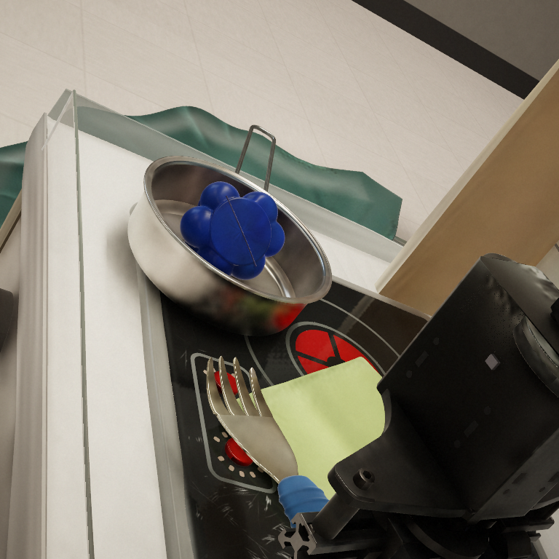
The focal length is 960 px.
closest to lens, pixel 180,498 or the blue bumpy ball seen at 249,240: pixel 180,498
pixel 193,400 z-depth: 14.5 in
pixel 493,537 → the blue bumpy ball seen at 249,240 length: 7.8 in
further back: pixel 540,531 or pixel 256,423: pixel 540,531
